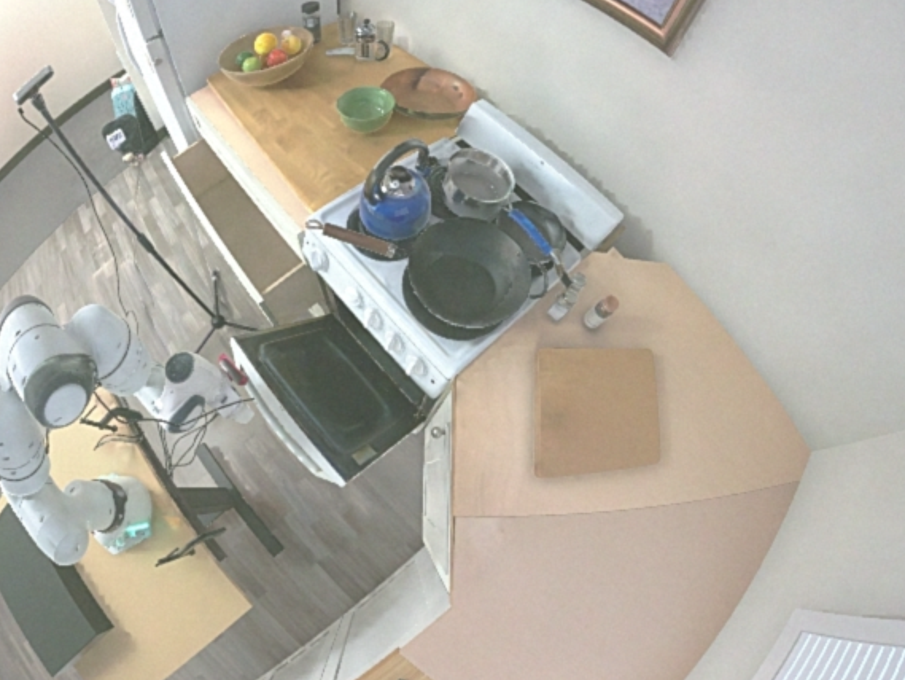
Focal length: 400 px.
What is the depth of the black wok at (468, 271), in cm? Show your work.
Real span: about 24.3 cm
Edge pixels: (423, 230), (514, 313)
Span in the image = sqrt((514 - 423)^2 + (313 - 230)^2) = 123 px
Distance = focal length * real span / span in the image = 400 * 24.3 / 123 = 79.0 cm
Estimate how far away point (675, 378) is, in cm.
88.7
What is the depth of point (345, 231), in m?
0.714
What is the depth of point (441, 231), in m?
0.804
